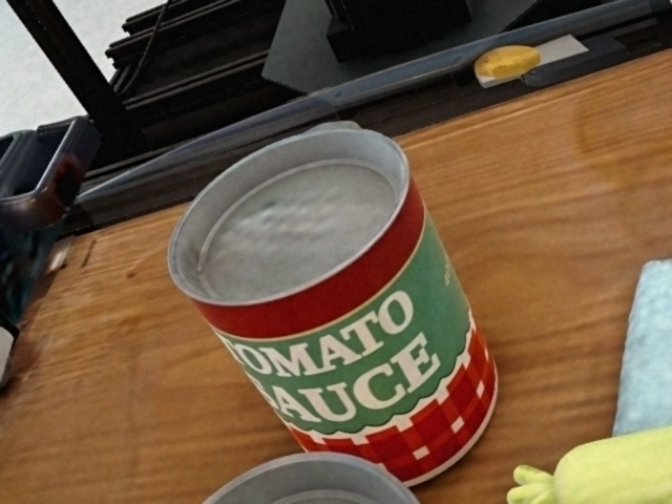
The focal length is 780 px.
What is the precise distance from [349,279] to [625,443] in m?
0.07

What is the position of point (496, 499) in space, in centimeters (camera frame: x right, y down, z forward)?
(4.3, 6.6, 20.9)

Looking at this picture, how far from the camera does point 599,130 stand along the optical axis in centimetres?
30.3

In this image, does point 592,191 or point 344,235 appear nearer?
point 344,235

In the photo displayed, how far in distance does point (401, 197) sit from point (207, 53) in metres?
0.62

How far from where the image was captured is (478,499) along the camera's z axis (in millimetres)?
211

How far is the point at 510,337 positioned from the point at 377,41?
0.28 metres

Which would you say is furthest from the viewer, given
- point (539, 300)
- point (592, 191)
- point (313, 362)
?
point (592, 191)

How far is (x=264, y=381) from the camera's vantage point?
0.20m

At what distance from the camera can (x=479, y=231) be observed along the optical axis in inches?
11.39

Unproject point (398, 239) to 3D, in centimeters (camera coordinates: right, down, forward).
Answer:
(1.5, -0.3, 18.1)

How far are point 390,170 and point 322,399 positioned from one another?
0.203ft

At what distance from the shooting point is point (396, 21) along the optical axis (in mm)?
456

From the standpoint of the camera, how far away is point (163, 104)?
61.7 centimetres

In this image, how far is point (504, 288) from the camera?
26.3 cm

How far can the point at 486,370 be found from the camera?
8.87 inches

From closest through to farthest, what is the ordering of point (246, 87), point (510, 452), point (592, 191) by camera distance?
1. point (510, 452)
2. point (592, 191)
3. point (246, 87)

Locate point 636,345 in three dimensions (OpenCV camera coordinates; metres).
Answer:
(0.082, 0.026, 0.212)

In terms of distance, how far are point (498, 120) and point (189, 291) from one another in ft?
0.64

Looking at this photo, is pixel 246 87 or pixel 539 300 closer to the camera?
pixel 539 300

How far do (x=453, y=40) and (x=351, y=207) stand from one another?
282mm

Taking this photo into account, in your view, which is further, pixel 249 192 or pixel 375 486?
pixel 249 192

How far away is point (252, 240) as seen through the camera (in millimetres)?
206
